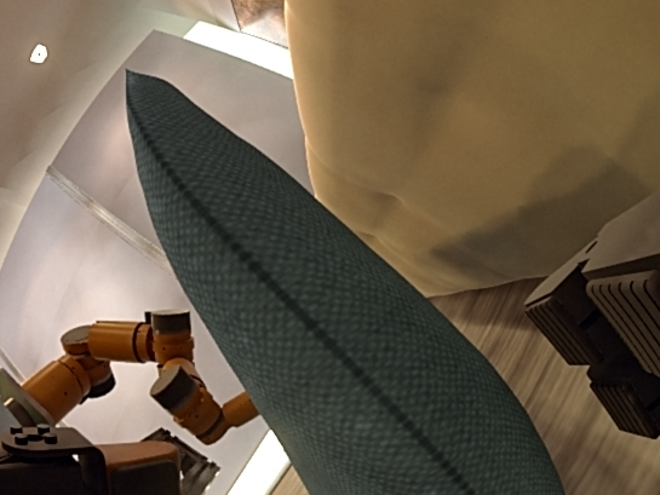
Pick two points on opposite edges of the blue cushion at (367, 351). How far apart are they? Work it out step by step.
Real size: about 7.6 cm
Edge pixels: (261, 417), (438, 309)
Size in pixels = sqrt((438 - 261)^2 + (417 - 309)^2) = 207 px
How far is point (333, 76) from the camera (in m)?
0.216
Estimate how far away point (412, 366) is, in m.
0.107
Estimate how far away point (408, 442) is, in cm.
9.9
